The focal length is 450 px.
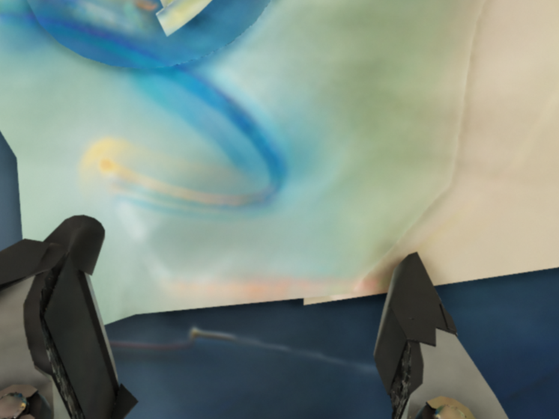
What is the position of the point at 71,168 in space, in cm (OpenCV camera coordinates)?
(-6.1, -1.2, 13.0)

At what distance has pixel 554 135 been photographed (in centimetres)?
12.0

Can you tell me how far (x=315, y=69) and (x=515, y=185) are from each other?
0.200 ft

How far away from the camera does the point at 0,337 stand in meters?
0.073

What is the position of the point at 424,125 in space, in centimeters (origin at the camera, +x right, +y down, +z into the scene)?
(3.8, -2.2, 12.1)

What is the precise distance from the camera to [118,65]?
124mm

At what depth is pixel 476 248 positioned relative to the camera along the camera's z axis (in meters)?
0.125

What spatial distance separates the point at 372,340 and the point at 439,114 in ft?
0.220

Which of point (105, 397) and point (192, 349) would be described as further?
point (192, 349)

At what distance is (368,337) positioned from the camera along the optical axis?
0.136 metres

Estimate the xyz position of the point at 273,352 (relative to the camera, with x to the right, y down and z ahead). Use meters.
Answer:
(-0.002, 0.044, 0.139)

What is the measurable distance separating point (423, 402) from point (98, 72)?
117 millimetres

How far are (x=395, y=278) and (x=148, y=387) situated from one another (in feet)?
0.285

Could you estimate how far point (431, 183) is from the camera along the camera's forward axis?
0.123 meters

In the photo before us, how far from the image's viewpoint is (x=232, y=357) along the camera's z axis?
0.461ft

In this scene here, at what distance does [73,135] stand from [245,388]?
0.305 feet

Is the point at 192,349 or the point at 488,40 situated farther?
the point at 192,349

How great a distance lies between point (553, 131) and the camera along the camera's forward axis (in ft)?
0.395

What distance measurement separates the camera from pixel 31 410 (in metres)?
0.068
